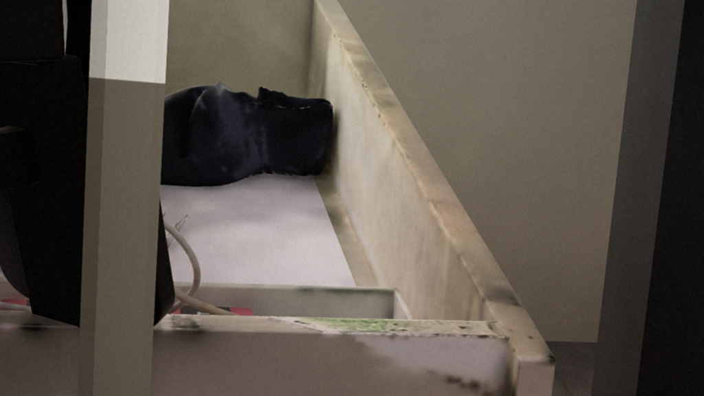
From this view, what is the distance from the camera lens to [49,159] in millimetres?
792

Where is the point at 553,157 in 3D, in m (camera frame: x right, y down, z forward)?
(0.288, -0.059, 2.869)

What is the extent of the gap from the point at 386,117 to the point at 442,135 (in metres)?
1.63

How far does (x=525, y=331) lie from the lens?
2.879 feet

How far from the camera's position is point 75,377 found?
845 mm

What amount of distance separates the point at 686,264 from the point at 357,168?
0.33 m

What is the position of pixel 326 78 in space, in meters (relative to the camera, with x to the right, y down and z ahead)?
(-0.019, -0.088, 1.471)

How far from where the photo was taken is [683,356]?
1.54 metres

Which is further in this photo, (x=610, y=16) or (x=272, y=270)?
(x=610, y=16)

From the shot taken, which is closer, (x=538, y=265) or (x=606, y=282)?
(x=606, y=282)

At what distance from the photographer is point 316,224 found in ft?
4.34

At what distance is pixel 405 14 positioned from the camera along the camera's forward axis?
2.78 m

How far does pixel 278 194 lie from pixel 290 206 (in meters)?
0.03

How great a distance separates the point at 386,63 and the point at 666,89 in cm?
132.6

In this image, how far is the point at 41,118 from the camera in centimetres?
78.2

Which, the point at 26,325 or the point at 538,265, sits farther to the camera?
the point at 538,265

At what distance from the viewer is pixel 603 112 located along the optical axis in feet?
9.37
